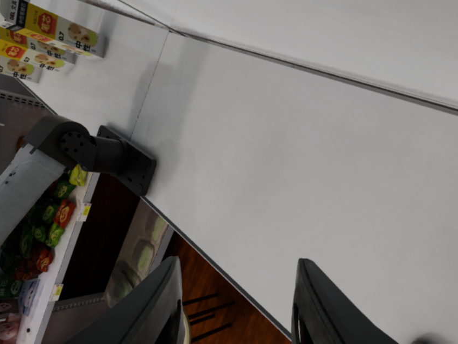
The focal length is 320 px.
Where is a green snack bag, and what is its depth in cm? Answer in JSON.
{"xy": [40, 236], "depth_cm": 144.0}
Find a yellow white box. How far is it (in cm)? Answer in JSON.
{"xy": [29, 16], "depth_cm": 57.2}
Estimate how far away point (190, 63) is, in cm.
52.0
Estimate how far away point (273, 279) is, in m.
0.385
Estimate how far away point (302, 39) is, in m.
0.275
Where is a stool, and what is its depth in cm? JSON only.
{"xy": [187, 324], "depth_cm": 132.2}
